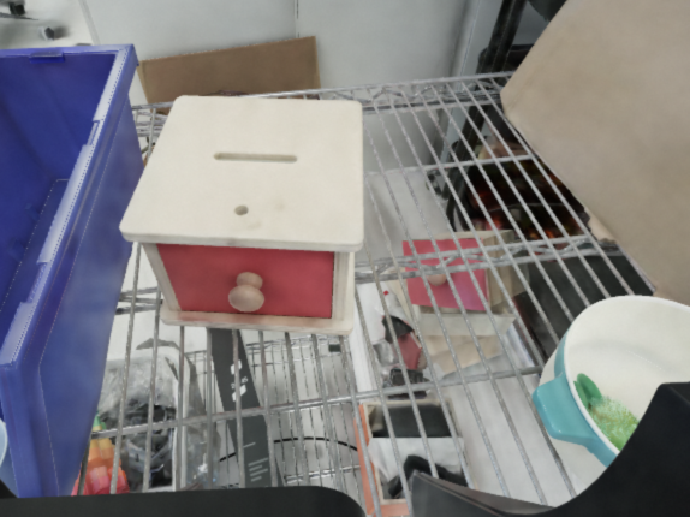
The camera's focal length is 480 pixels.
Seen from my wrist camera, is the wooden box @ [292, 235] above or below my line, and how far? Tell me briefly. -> 1.9 cm up relative to the gripper axis.
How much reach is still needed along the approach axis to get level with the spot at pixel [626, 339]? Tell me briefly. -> 18.0 cm in the pointing direction.
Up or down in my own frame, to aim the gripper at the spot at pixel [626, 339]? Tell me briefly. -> Move down.
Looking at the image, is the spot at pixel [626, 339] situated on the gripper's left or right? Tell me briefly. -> Easy: right.
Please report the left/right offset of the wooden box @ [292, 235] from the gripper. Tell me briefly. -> I'd say 0.4 cm left.
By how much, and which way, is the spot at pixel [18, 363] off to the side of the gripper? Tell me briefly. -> Close to 12.3 cm left.
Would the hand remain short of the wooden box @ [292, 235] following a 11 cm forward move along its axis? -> yes
